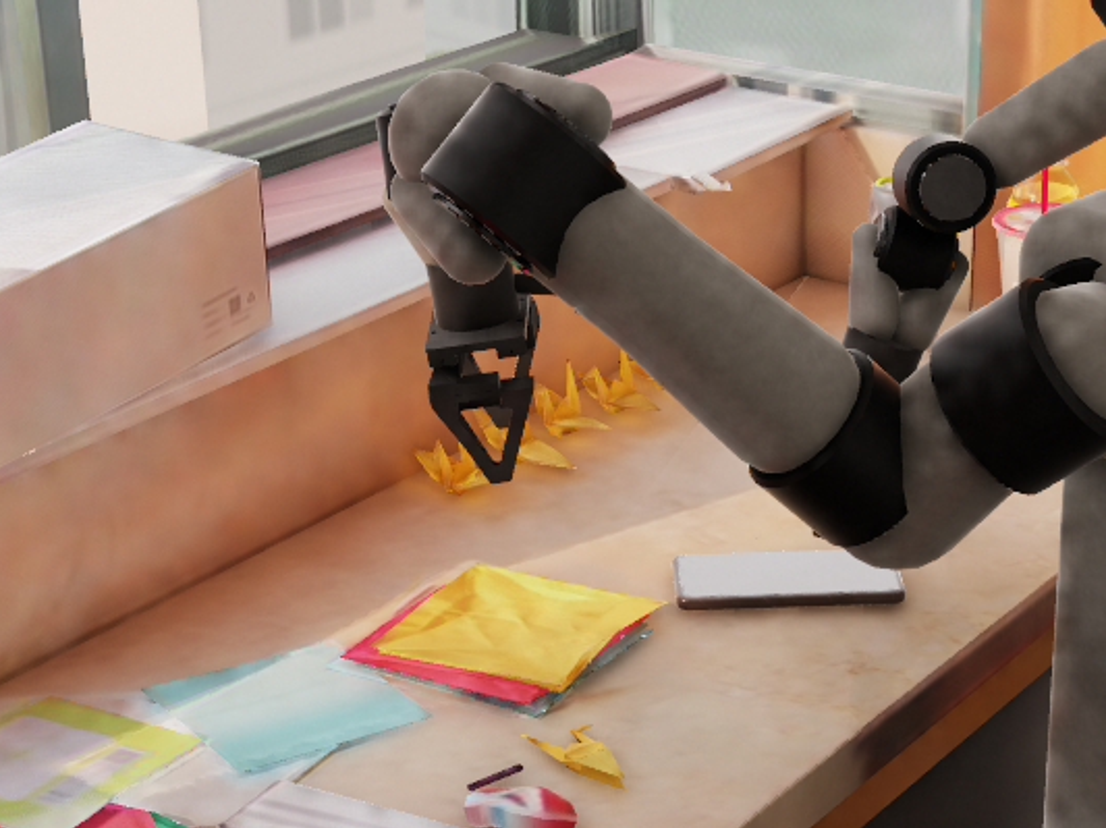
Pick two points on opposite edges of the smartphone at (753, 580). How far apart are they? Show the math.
Physical size ≈ 17.0 cm
Edge pixels: (674, 583), (900, 575)
Size in pixels = √((900 - 674)² + (583 - 575)²) = 226 px
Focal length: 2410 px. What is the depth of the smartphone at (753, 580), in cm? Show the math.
Depth = focal length × physical size / size in pixels = 2410 × 17.0 / 226 = 181.3 cm
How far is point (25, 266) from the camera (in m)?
1.611
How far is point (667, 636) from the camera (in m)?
1.754
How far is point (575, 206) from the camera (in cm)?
117.1
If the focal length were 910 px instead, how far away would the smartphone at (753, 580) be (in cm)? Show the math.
Depth = focal length × physical size / size in pixels = 910 × 17.0 / 226 = 68.5 cm
